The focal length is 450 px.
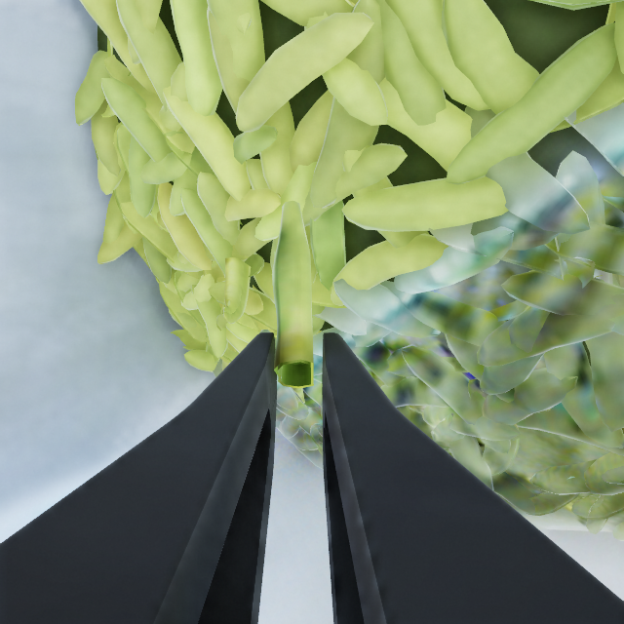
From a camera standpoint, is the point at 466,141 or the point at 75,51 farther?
the point at 75,51

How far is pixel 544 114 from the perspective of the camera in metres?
0.099

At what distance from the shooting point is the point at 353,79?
0.105m

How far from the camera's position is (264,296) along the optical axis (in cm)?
20.7

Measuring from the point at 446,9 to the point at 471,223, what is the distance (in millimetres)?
48

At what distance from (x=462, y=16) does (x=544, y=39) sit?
21 mm

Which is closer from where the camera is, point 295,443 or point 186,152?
point 186,152

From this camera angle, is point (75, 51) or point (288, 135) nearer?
point (288, 135)

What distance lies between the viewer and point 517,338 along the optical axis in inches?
4.84

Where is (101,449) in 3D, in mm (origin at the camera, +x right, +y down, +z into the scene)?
(-100, 66, 215)

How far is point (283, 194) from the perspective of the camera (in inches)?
5.68

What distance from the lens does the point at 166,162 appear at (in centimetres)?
17.1

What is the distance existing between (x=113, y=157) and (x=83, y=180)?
0.020 meters

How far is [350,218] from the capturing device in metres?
0.127

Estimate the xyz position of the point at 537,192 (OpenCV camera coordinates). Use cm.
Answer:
(5.0, -2.6, 9.9)

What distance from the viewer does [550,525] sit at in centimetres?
19.1

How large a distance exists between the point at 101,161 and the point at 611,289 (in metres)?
0.195
